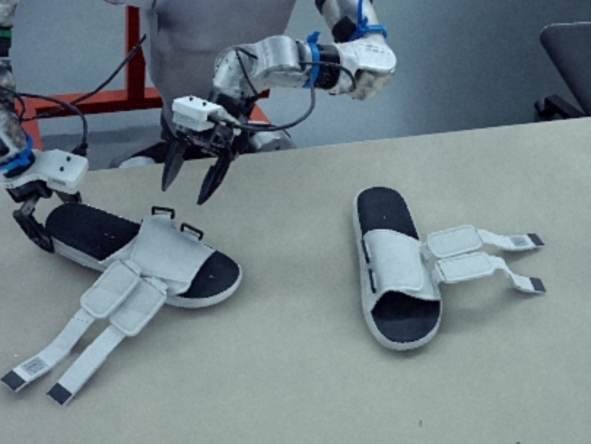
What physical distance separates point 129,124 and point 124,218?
1.279m

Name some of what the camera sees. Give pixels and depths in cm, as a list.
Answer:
- white sandal (387, 272): 133.6 cm

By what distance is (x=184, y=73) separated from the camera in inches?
58.19

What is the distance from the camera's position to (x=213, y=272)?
1346mm

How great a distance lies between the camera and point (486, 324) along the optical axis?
1.373 meters

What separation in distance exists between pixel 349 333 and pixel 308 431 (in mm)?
160

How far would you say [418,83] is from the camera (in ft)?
9.571

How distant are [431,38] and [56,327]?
204.0cm

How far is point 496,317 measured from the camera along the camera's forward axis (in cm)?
138.4

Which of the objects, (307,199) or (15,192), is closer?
(15,192)

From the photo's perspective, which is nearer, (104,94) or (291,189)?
(291,189)

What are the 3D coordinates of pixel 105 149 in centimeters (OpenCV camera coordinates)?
(-48.2, -18.4, 258.3)

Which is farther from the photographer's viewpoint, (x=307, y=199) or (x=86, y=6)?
(x=86, y=6)

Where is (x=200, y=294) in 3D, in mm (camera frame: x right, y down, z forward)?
(-123, 94, 1318)

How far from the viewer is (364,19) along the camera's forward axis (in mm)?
1359

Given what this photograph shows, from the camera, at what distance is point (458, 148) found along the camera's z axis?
1601mm

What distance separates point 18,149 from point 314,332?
1.453 feet

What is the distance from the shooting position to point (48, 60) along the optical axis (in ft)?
9.124
